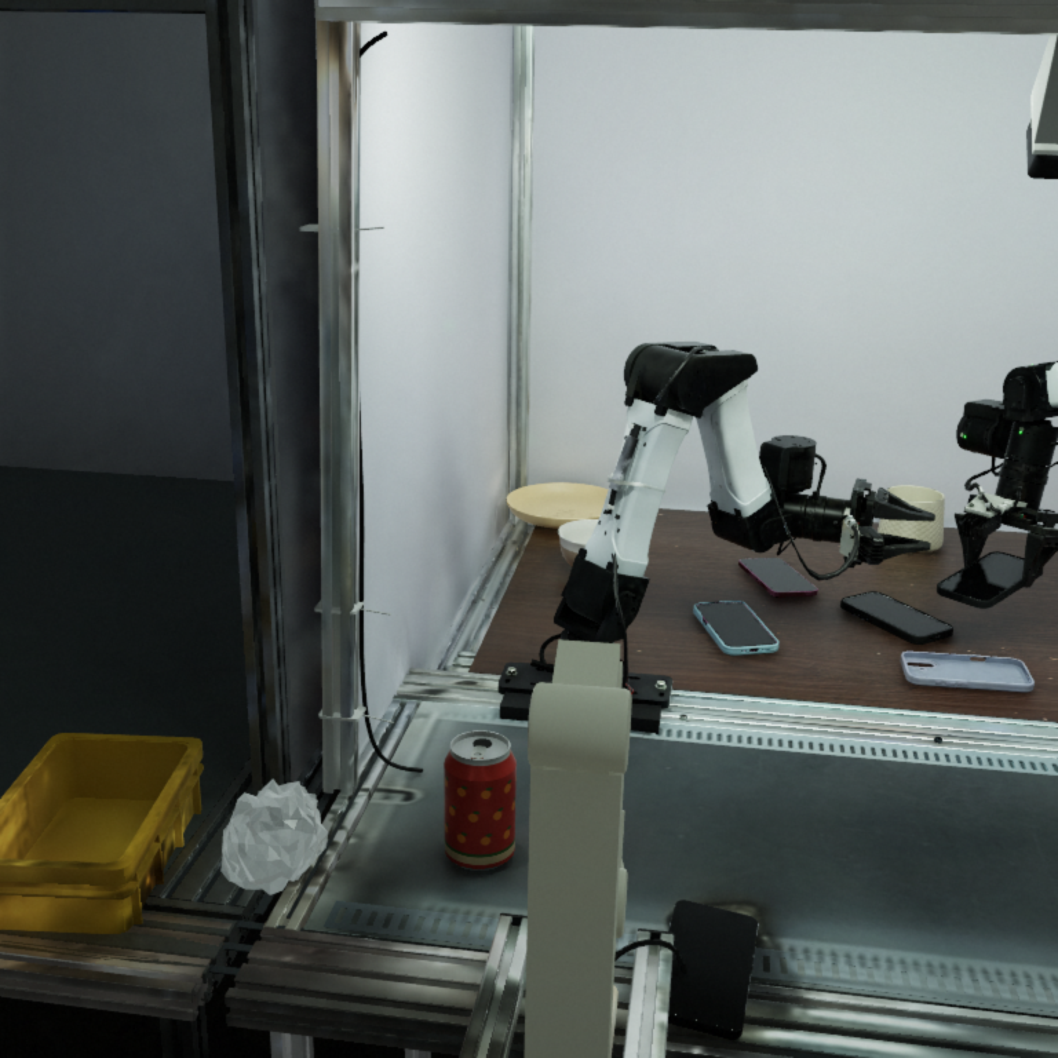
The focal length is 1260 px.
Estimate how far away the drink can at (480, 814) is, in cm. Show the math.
Real size ≈ 12.6 cm
Edge pixels: (480, 730), (480, 870)
Size in pixels = 870 − 730 = 140 px
Distance from the camera = focal length × real size ÷ size in pixels = 1260 × 12.6 ÷ 140 = 113.4 cm
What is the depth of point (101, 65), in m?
2.138
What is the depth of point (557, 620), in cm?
148.0
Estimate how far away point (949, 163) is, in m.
1.979
